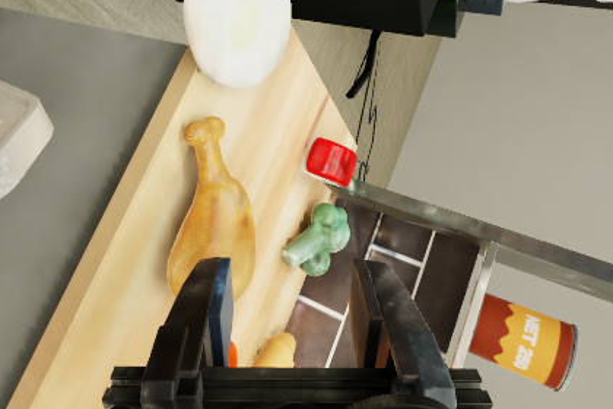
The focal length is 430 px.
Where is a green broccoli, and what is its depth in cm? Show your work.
Location: (315, 247)
Opposite edges: (299, 267), (343, 208)
Apparent size = sqrt((343 - 299)^2 + (267 - 208)^2) = 74 px
Actual size: about 5.7 cm
Depth = focal length * actual size / apparent size = 430 * 5.7 / 74 = 33.1 cm
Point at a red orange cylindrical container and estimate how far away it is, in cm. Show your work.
Location: (510, 329)
Opposite edges: (514, 372), (536, 311)
Apparent size = sqrt((536 - 514)^2 + (372 - 311)^2) = 65 px
Actual size: about 4.2 cm
Depth = focal length * actual size / apparent size = 430 * 4.2 / 65 = 27.8 cm
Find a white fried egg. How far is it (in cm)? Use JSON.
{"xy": [224, 16], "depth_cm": 17.6}
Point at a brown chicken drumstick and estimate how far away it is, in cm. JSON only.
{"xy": [225, 228], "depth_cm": 18.1}
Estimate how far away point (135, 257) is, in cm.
17.8
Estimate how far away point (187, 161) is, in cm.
19.0
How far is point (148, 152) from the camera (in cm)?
17.3
